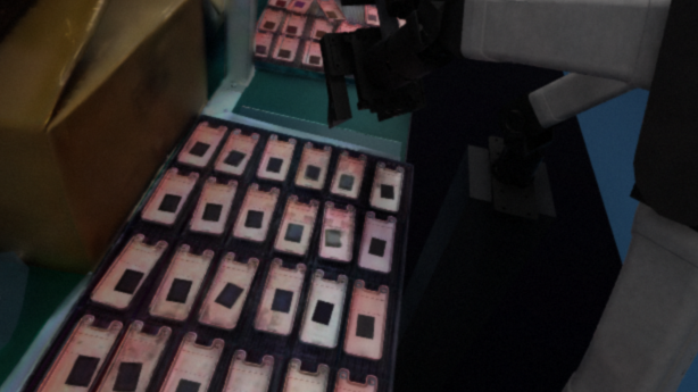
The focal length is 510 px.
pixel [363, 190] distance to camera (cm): 76
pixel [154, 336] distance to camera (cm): 53
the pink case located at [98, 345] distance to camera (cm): 51
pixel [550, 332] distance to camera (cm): 157
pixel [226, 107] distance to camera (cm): 86
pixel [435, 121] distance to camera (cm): 231
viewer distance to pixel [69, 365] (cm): 49
